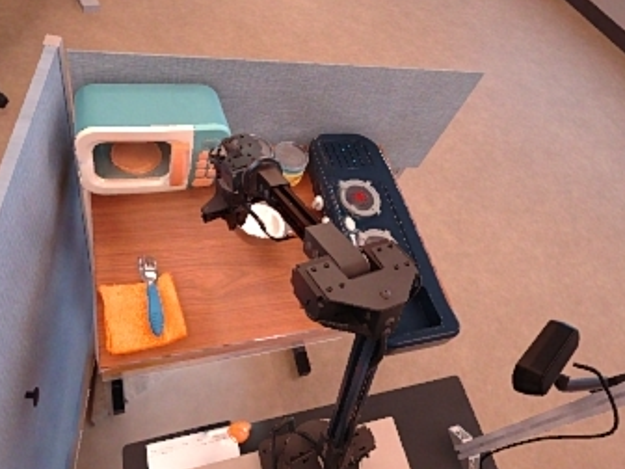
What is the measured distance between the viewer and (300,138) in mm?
1004

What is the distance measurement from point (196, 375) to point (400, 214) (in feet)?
2.697

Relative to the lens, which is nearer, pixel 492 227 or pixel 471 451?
pixel 471 451

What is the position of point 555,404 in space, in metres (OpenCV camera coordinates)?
(0.829, 0.580, 1.704)

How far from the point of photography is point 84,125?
2.298 ft

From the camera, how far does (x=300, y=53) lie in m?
2.357

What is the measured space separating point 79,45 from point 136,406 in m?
1.463

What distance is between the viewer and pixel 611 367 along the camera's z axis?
186.2cm

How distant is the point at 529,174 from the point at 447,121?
1.463 m

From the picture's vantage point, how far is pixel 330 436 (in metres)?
0.528

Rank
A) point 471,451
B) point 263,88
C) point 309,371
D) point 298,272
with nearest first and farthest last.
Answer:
point 298,272 < point 471,451 < point 263,88 < point 309,371

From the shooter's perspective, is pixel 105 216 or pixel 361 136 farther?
pixel 361 136

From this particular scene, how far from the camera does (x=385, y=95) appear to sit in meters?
0.963

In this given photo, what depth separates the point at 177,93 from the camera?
77.8 cm

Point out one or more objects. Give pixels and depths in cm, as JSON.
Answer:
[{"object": "orange cloth", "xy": [118, 321], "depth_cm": 70.4}, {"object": "blue handled fork", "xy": [149, 276], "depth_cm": 75.3}]

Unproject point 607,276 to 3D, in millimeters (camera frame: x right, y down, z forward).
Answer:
(1265, 177, 2126)

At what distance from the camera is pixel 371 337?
1.321 feet

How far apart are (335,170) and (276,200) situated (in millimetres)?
443
